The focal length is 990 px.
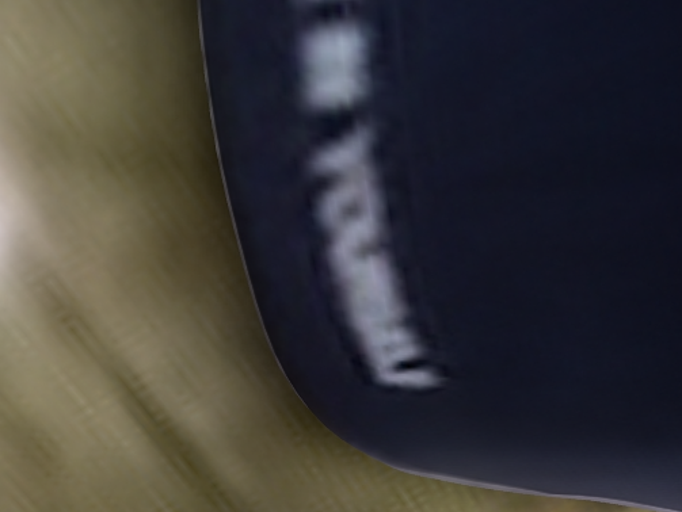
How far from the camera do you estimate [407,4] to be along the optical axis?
0.080 m

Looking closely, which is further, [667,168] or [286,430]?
[286,430]

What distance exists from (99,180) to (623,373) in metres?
0.060

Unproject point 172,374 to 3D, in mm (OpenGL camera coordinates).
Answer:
(-21, -15, -121)

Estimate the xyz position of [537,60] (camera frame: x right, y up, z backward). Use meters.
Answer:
(0.016, 0.016, -0.080)

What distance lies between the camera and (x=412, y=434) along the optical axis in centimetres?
11.0

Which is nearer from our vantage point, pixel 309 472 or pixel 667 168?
pixel 667 168

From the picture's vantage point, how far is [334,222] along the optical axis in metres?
0.087

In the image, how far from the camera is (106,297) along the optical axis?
11.6cm

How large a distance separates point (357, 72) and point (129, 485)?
0.228ft

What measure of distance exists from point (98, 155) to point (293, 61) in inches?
1.38

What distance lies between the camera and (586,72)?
0.264 feet

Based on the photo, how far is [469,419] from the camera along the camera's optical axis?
108 millimetres

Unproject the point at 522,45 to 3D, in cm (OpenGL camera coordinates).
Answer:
(1.5, 1.7, -8.0)

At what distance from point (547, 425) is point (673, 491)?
0.030m

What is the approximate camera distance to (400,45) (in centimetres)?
8.1

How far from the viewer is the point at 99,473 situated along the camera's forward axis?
125mm

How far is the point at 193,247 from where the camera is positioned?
11.5cm

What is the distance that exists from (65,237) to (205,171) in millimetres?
18

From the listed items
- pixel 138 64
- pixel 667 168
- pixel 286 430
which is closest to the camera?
pixel 667 168

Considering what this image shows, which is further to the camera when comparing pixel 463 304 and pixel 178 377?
pixel 178 377

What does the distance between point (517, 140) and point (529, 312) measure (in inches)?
0.72

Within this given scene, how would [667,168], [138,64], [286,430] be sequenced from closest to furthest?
[667,168] < [138,64] < [286,430]
